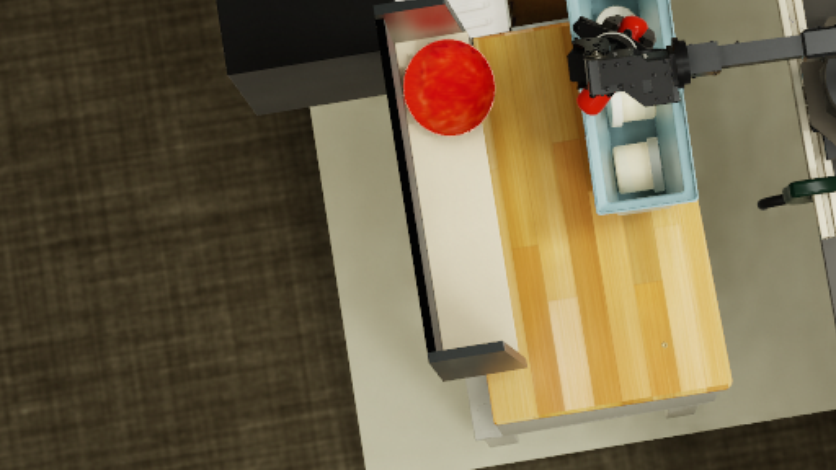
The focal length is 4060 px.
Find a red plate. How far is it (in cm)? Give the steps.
Position in the image: (444, 67)
Edges: (449, 39), (449, 136)
Span in the image = 136 - 39 = 97 px
Real span: about 9.9 cm
Depth = focal length * real span / span in the image = 4060 * 9.9 / 97 = 414.4 cm
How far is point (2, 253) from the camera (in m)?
4.94
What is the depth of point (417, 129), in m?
4.09
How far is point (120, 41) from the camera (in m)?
4.98
